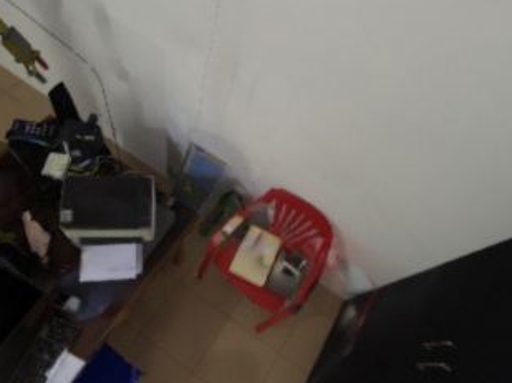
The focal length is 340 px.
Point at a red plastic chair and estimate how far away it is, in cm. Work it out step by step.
Location: (259, 261)
Opposite edges: (240, 291), (314, 207)
Size in the image = √((314 − 240)² + (291 − 207)²) = 112 px
Physical size ≈ 62.0 cm
Depth = focal length × physical size / size in the image = 340 × 62.0 / 112 = 188.2 cm
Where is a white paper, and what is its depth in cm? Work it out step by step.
Location: (100, 267)
Opposite edges: (81, 262), (135, 262)
Size in the image = 135 − 81 = 54 px
Physical size ≈ 22.0 cm
Depth = focal length × physical size / size in the image = 340 × 22.0 / 54 = 138.5 cm
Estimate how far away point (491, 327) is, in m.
1.07
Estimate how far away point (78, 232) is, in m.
1.33
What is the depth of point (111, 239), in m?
1.43
